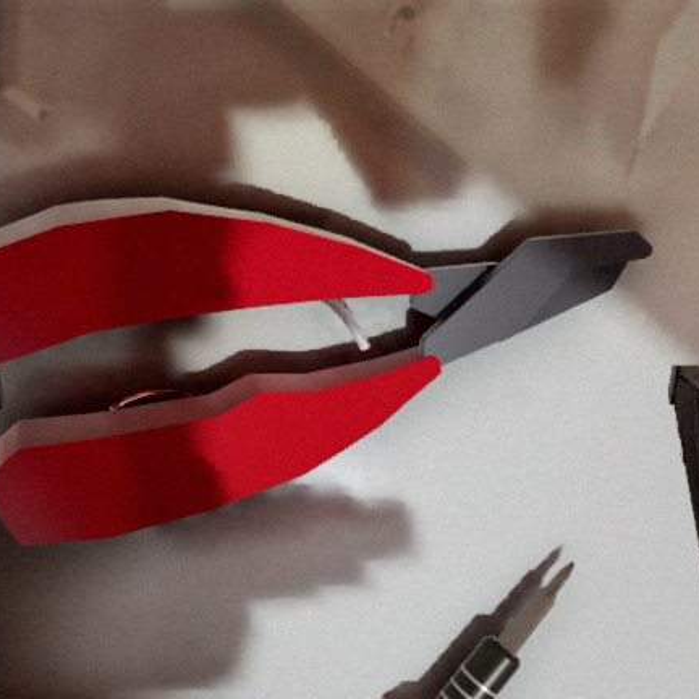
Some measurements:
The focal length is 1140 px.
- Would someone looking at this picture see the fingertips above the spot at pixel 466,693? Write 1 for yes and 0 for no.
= 1
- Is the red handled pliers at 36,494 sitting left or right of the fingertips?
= left
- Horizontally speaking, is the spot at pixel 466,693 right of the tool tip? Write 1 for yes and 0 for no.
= 1
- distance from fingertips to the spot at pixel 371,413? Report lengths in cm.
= 6.5
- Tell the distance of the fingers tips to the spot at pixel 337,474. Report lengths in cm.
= 8.1
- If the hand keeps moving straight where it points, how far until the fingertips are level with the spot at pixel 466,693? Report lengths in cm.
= 3.4
